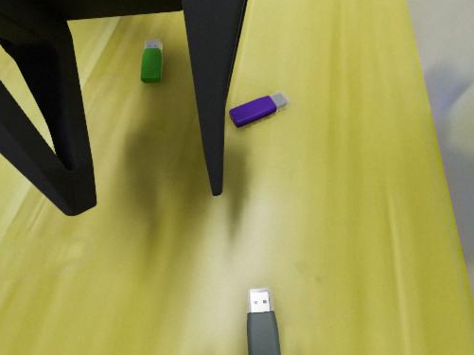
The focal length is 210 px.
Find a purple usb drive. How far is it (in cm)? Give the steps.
Location: (261, 108)
Edge pixels: (231, 119), (274, 102)
Apparent span = √((274 - 231)² + (119 - 102)²) = 46 px
Real span ≈ 4.0 cm
Depth = focal length · real span / apparent span = 210 · 4.0 / 46 = 18.3 cm
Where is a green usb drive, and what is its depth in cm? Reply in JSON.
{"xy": [148, 67], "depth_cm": 20.1}
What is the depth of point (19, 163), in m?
0.060
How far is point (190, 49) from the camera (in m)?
0.050
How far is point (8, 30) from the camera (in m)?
0.067
